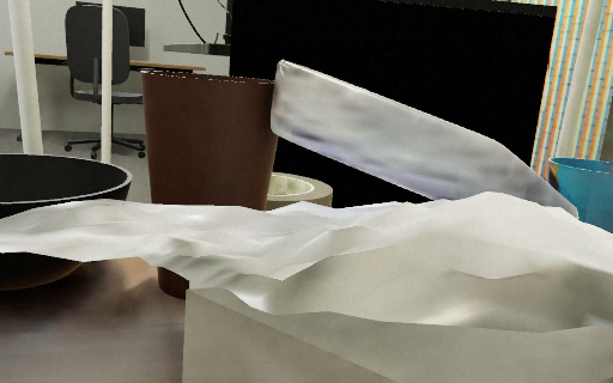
Need to know the nearer one: the surface at x=455, y=251 or the surface at x=552, y=193.
The surface at x=455, y=251.
How far from the camera would you say the surface at x=263, y=280 is? A rough figure will do.
About 5 inches.
The surface at x=211, y=190 is how far from the camera? A rough figure will do.
About 13 inches.
